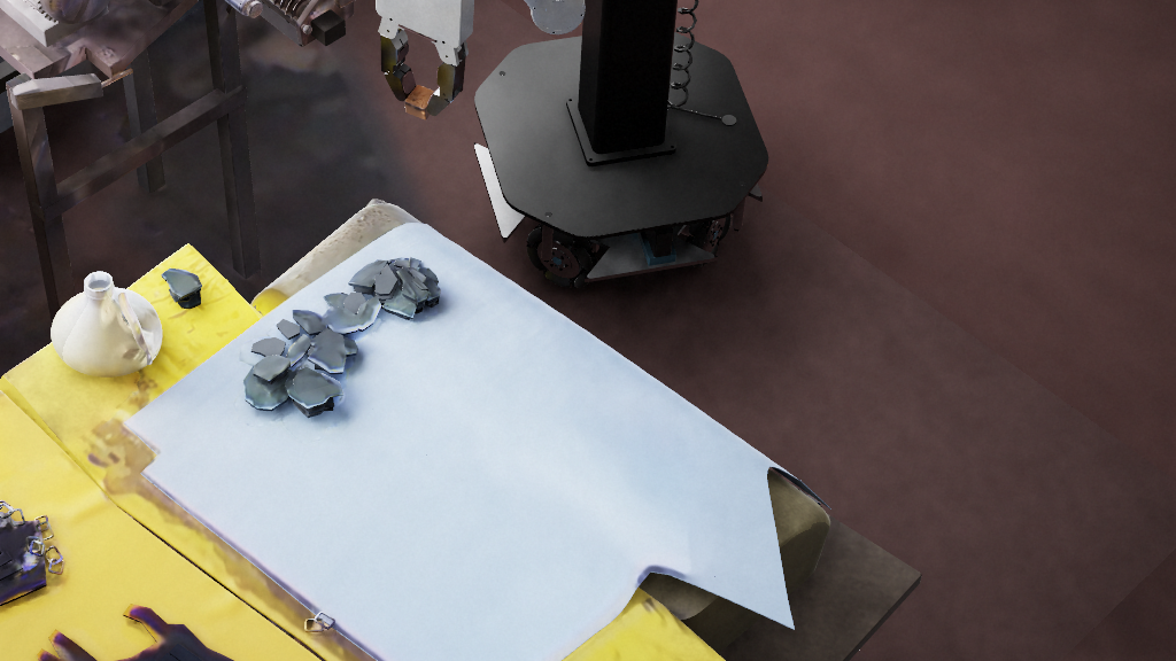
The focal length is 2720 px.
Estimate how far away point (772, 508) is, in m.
3.983
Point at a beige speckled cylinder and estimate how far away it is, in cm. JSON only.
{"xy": [383, 217], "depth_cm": 432.0}
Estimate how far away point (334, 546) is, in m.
3.889
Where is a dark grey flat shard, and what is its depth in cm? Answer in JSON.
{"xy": [327, 345], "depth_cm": 409.9}
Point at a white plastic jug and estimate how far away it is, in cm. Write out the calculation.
Position in the image: (93, 316)
Edges: (65, 304), (151, 362)
Apparent size = √((151 − 65)² + (362 − 304)²) = 104 px
Real size ≈ 15.5 cm
Distance from the camera = focal length × real size ÷ apparent size = 2720 × 15.5 ÷ 104 = 405.4 cm
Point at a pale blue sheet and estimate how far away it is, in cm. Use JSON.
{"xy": [449, 473], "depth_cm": 397.6}
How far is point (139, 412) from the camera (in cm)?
402.7
